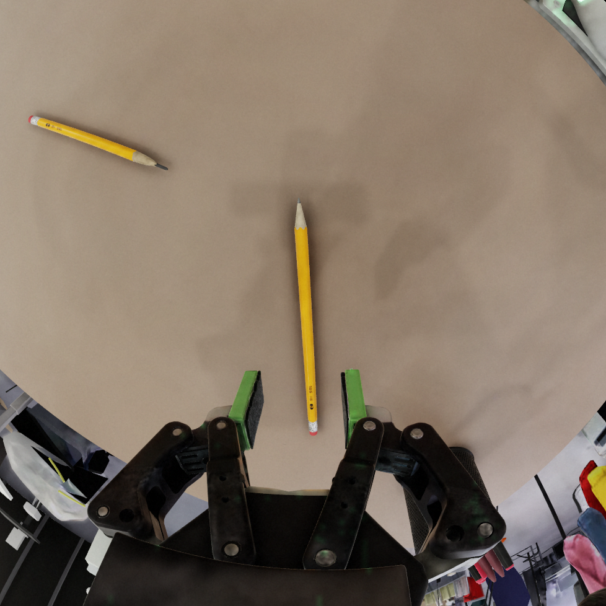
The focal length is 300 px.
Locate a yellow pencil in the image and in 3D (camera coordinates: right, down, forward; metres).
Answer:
(311, 386), at (0.006, 0.061, 0.209)

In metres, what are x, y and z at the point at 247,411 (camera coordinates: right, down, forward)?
(-0.024, 0.047, 0.122)

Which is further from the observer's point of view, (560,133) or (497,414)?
(497,414)

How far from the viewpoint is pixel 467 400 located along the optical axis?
21.8cm

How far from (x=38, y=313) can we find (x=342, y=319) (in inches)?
11.48

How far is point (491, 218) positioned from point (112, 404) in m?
0.366

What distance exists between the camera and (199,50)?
0.131 m

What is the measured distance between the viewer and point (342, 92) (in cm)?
14.1

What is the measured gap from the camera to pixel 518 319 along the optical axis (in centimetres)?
18.8

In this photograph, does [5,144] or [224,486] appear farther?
[5,144]

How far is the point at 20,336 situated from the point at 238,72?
1.139 ft

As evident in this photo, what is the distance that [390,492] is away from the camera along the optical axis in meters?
0.273

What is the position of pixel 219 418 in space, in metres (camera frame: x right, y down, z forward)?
(-0.035, 0.048, 0.114)

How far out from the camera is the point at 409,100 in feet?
0.458

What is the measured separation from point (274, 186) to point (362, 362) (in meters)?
0.133

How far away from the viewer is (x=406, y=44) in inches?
4.89

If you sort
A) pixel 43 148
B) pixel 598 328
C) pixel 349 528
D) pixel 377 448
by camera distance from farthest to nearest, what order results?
pixel 598 328 > pixel 43 148 > pixel 377 448 > pixel 349 528

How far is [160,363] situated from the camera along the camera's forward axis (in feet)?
0.720
